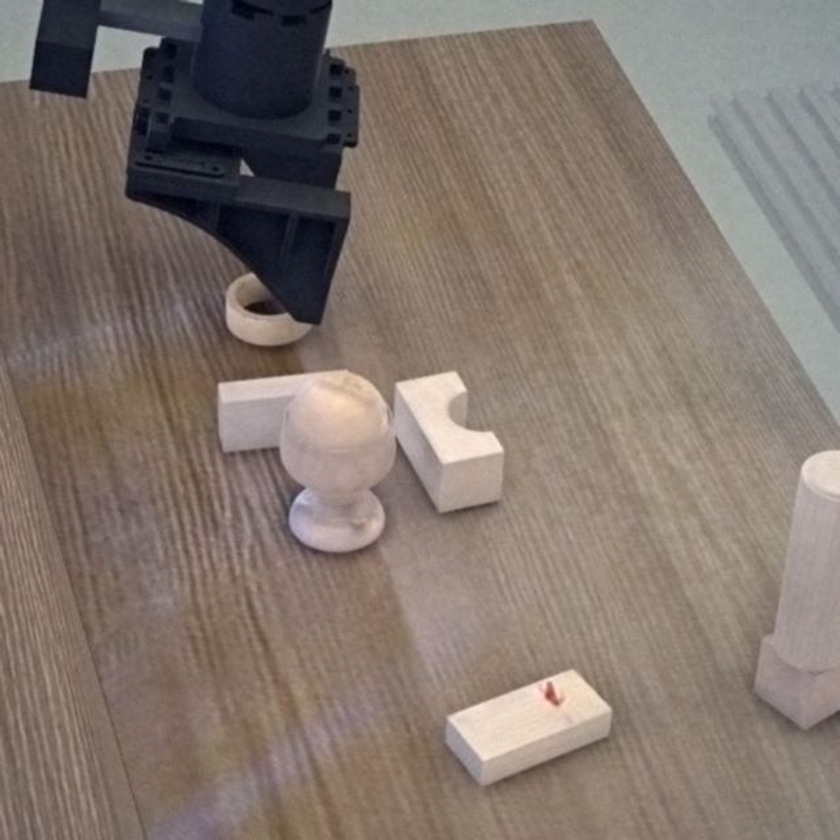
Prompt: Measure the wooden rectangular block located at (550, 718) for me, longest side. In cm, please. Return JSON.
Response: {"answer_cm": 6.3}

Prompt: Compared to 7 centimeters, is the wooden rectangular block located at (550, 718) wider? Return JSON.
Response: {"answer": false}

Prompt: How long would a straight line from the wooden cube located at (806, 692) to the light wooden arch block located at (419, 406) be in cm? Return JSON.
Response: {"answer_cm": 23.1}

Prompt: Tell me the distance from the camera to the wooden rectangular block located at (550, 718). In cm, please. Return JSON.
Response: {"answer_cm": 111.9}

